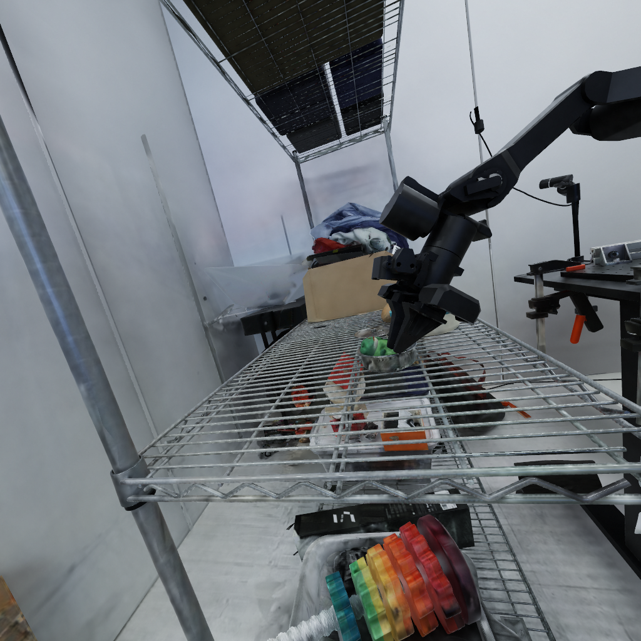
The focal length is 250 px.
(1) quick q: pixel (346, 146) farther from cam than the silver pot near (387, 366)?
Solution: yes
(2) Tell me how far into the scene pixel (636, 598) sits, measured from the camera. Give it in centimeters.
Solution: 59.0 cm
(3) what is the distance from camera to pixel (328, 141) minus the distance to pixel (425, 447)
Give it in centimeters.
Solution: 55.9 cm
